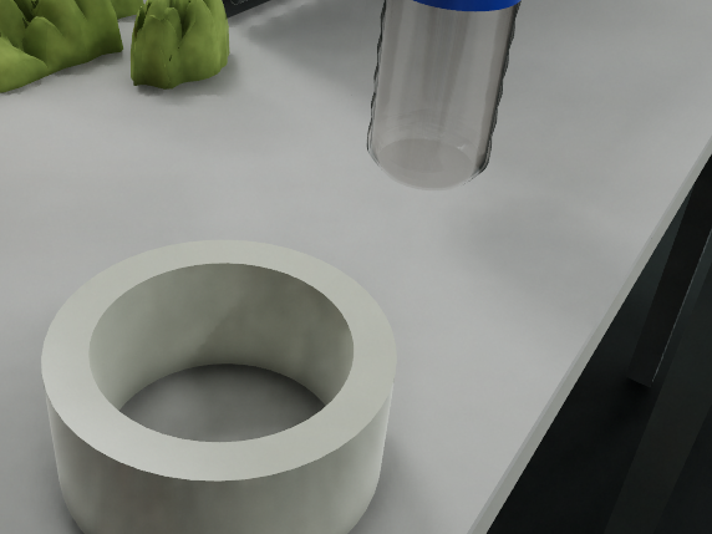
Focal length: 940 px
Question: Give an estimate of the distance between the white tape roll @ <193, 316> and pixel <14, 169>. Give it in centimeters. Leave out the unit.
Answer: 15.7

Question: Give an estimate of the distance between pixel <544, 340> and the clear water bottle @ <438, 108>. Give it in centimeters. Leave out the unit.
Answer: 11.3

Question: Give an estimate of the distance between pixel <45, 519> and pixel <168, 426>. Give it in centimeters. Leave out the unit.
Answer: 5.0

